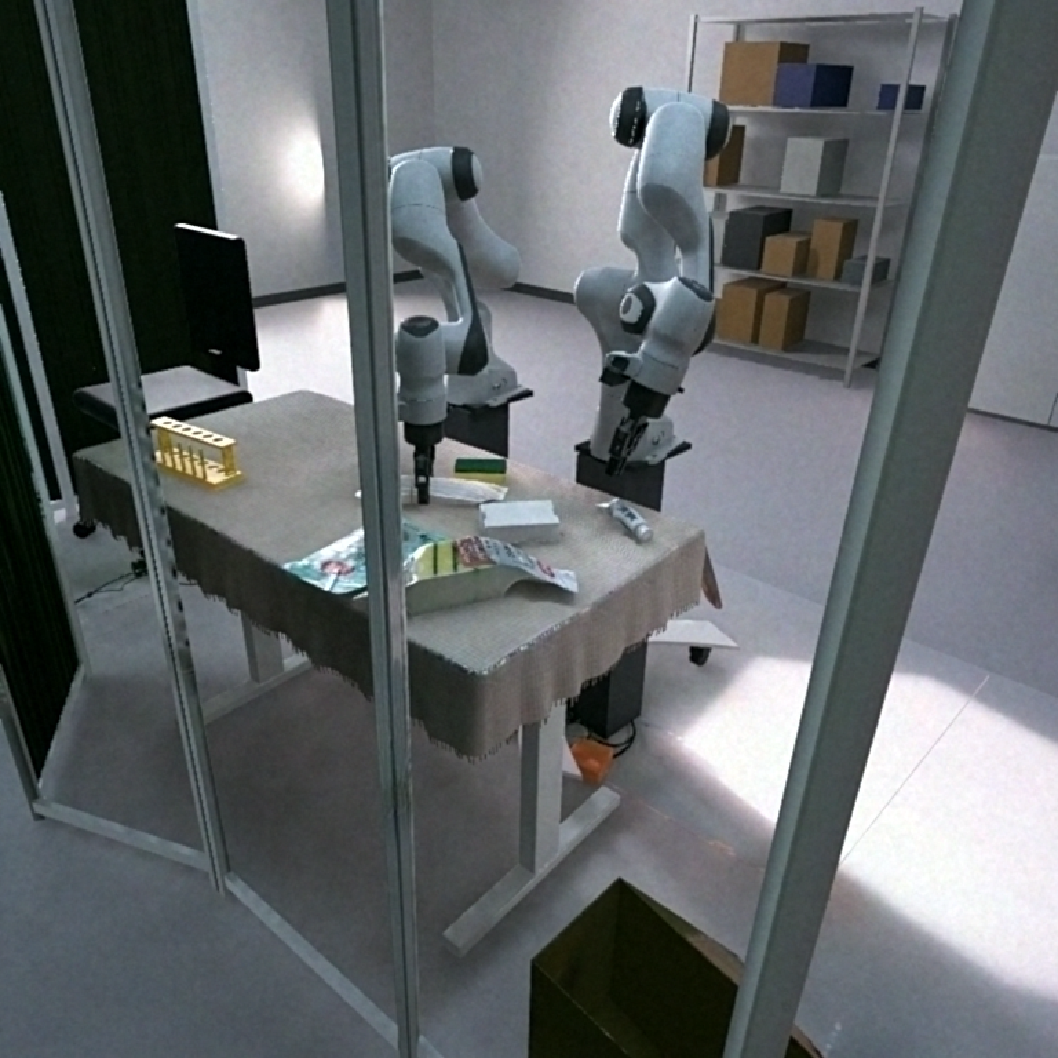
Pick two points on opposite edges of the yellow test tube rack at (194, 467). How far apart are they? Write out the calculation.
Actual span ≈ 10.2 cm
Edge pixels: (188, 479), (204, 431)
Apparent span = √((204 - 188)² + (479 - 431)²) = 51 px
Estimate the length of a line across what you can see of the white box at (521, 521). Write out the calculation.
Actual span ≈ 14.3 cm
Edge pixels: (479, 523), (559, 521)
Apparent span = √((559 - 479)² + (523 - 521)²) = 80 px
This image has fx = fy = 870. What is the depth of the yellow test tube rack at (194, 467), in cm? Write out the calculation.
Depth = focal length × actual span / apparent span = 870 × 10.2 / 51 = 174.0 cm
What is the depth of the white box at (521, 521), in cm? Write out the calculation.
Depth = focal length × actual span / apparent span = 870 × 14.3 / 80 = 155.5 cm
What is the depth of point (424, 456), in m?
1.61
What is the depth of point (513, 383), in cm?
224.9
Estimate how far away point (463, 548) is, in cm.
136.9
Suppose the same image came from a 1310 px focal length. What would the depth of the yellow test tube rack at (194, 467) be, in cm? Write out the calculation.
Depth = focal length × actual span / apparent span = 1310 × 10.2 / 51 = 262.0 cm
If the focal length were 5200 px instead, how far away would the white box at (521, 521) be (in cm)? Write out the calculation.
Depth = focal length × actual span / apparent span = 5200 × 14.3 / 80 = 929.5 cm
